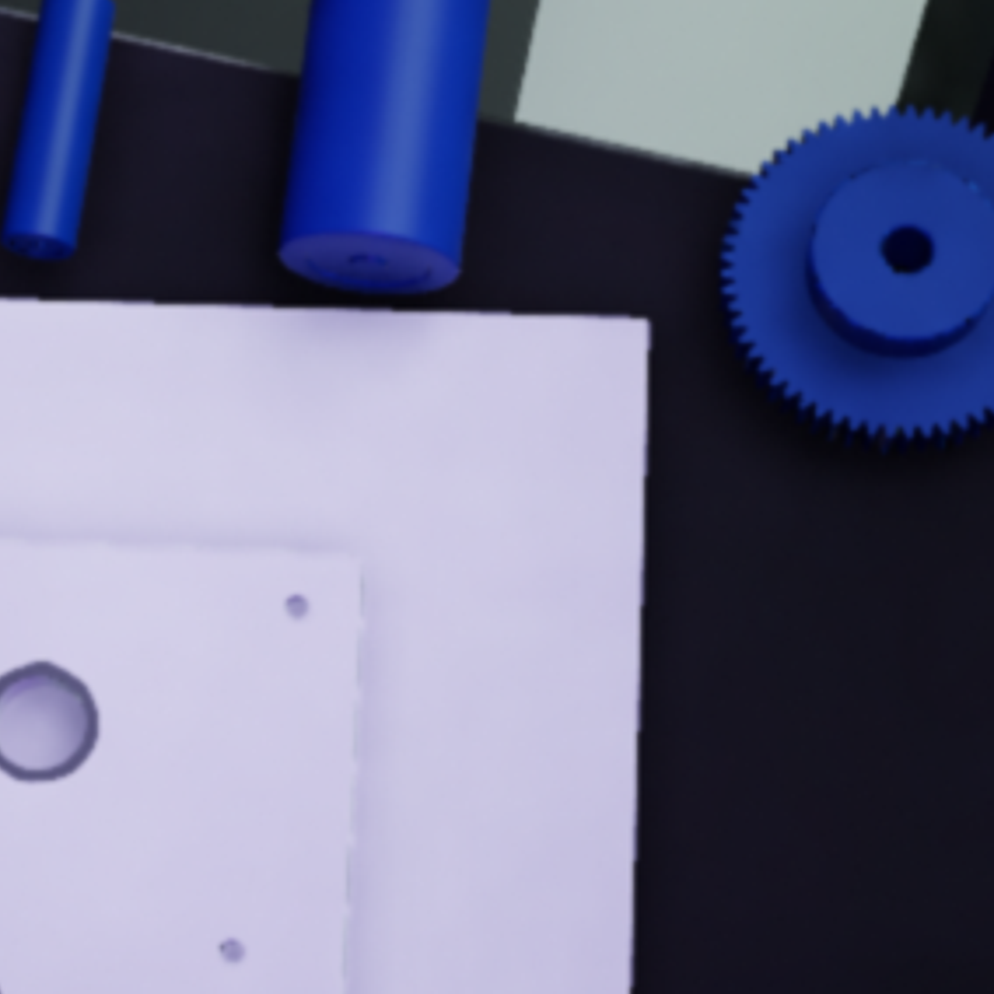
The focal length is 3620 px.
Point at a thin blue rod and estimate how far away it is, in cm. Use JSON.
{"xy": [61, 61], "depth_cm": 66.9}
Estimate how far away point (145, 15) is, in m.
1.269
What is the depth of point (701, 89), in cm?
124.1
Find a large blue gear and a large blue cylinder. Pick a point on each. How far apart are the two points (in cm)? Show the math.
Large blue gear: pixel (806, 285), depth ≈ 64.4 cm
Large blue cylinder: pixel (390, 75), depth ≈ 64.1 cm
Difference in the image plane ≈ 8.3 cm
Depth difference = 64.4 - 64.1 = 0.3 cm
Straight-line distance = sqrt(difference in the image plane^2 + depth difference^2) = sqrt(8.3^2 + 0.3^2) = 8.3 cm
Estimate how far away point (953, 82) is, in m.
0.848
